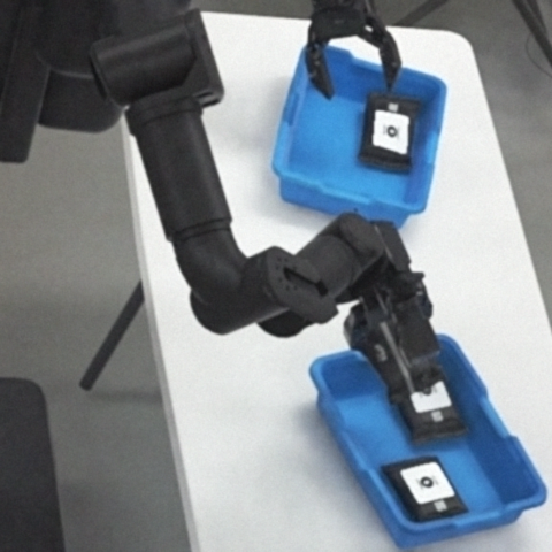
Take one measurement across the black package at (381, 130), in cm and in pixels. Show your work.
Real size ~ 8.0 cm
Edge pixels: (362, 127), (413, 135)
Apparent size = sqrt((413 - 362)**2 + (135 - 127)**2) = 52 px
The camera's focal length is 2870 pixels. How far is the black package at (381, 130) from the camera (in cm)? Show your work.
Depth = focal length * real size / apparent size = 2870 * 8.0 / 52 = 441.5 cm
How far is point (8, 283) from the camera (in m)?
5.13
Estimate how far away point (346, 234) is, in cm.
361.9
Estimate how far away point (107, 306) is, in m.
5.15
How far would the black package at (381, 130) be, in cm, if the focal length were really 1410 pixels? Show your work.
Depth = focal length * real size / apparent size = 1410 * 8.0 / 52 = 216.9 cm
